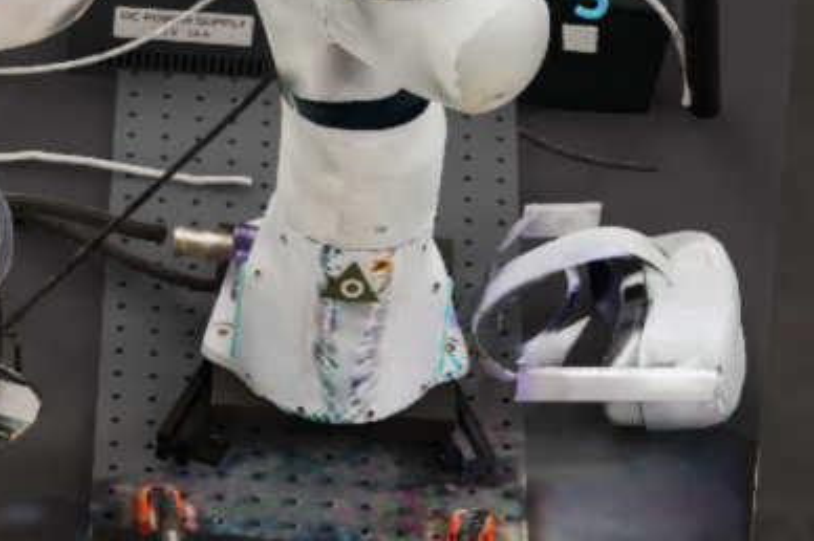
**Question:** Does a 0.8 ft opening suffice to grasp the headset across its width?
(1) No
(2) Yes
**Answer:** 2

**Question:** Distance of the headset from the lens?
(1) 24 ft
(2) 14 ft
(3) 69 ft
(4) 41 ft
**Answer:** 2

